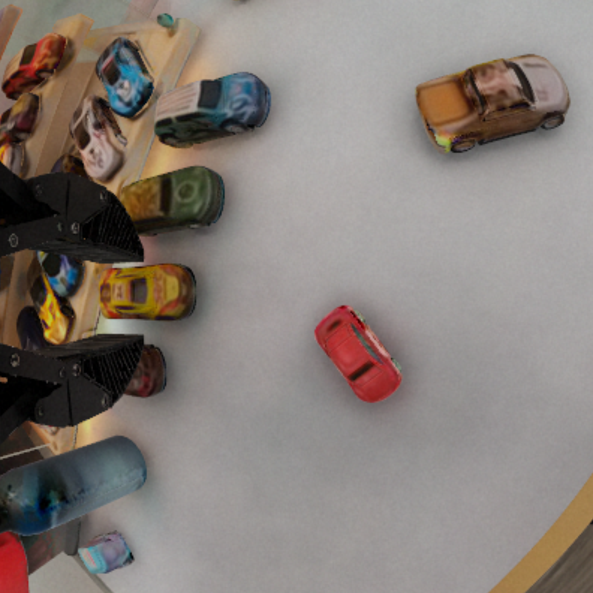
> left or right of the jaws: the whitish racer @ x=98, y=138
left
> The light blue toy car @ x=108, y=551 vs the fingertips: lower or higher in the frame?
lower
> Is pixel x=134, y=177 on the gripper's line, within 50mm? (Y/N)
N
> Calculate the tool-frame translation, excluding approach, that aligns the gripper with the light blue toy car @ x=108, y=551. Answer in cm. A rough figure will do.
5cm to the left; 19cm down
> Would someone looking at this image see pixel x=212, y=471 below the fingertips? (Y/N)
Y
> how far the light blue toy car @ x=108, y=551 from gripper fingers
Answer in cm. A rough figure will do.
20cm
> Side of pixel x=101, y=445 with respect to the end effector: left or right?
left
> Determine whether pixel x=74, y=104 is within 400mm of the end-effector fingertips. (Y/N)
Y
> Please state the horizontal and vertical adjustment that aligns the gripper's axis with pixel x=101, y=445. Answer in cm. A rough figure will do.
3cm to the left; 9cm down
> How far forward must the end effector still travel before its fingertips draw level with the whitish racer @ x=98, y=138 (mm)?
7mm
